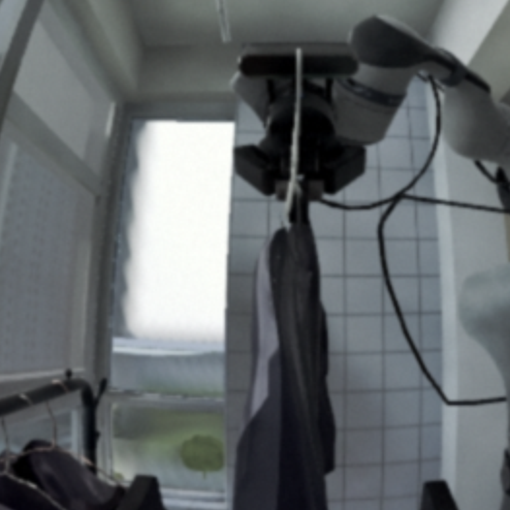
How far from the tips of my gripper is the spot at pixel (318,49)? 39.5 cm
